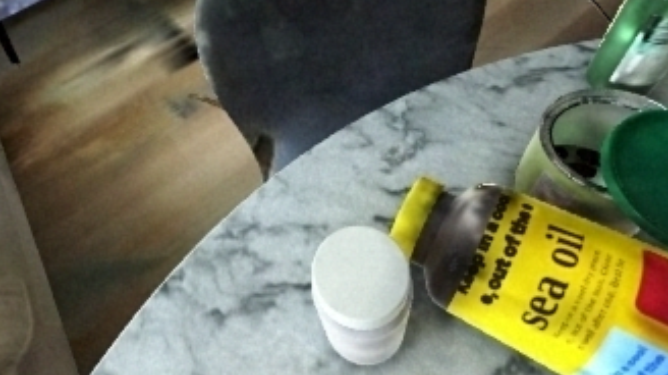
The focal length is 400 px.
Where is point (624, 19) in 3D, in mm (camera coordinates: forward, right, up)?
(306, 211, 124)

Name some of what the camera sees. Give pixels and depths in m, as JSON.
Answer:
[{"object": "white container", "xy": [367, 347], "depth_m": 0.216}]

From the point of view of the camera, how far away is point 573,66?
0.376 m

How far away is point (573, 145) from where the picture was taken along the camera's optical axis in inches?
13.02

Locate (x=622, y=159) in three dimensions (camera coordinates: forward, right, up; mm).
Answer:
(241, 160, 17)

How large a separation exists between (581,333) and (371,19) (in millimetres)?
488

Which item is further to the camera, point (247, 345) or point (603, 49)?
point (603, 49)

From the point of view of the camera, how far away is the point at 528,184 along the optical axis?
0.957ft

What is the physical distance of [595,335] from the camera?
0.201 meters

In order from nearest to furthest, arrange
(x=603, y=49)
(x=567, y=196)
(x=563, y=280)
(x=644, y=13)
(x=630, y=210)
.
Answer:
(x=563, y=280)
(x=630, y=210)
(x=567, y=196)
(x=644, y=13)
(x=603, y=49)

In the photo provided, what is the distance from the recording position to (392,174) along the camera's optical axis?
331 millimetres

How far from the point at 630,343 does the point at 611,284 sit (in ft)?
0.080

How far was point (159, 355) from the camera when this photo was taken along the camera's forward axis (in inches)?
10.69

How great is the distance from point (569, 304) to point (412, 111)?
0.204 meters

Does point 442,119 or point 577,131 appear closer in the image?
point 577,131

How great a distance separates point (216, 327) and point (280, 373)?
0.173 ft

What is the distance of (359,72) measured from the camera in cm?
64.0

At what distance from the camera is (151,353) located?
272 mm
